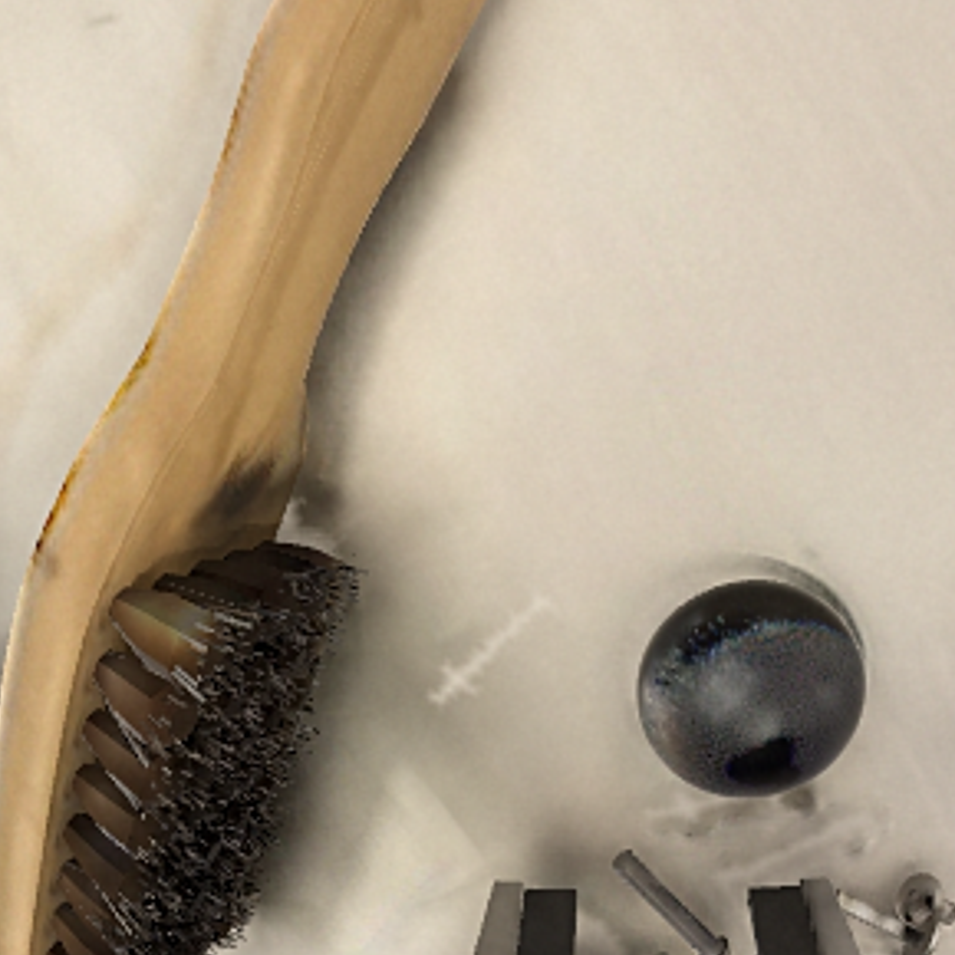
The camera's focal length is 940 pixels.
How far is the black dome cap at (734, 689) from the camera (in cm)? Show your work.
True size: about 3.2 cm
Endpoints: (636, 689), (866, 689)
Size in pixels = 866 - 636 = 230 px
Depth = focal length * true size / size in pixels = 940 * 3.2 / 230 = 13.1 cm
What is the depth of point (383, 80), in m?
0.090
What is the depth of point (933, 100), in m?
0.106
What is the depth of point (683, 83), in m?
0.106
